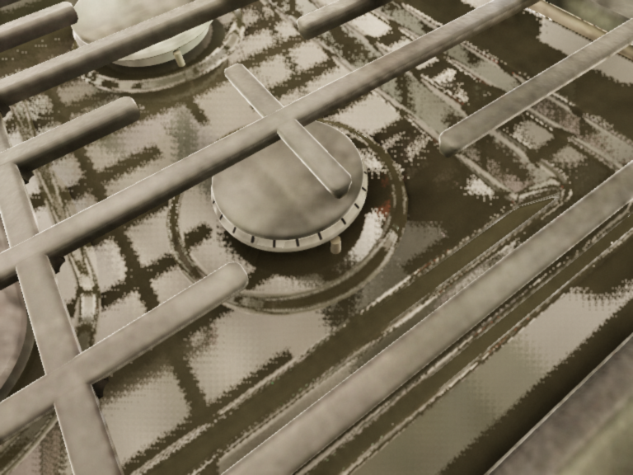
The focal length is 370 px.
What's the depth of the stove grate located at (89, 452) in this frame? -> 94 millimeters
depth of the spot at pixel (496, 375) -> 125 millimeters
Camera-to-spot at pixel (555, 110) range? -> 191 millimeters
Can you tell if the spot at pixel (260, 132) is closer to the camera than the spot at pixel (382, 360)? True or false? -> False
